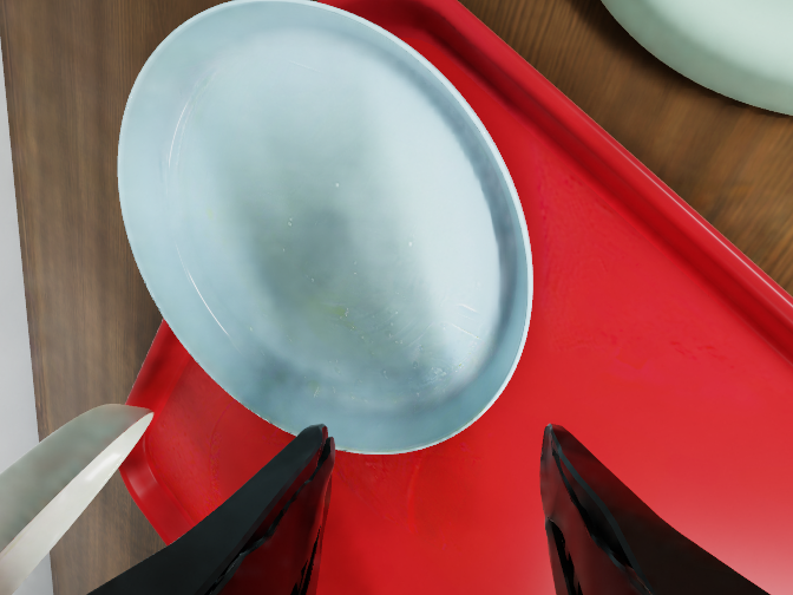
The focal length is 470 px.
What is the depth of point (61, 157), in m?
0.311
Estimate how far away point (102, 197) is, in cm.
30.1
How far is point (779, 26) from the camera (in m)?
0.107
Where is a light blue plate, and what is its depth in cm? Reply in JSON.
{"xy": [353, 289], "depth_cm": 20.2}
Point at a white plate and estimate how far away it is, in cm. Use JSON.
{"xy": [79, 457], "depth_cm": 18.1}
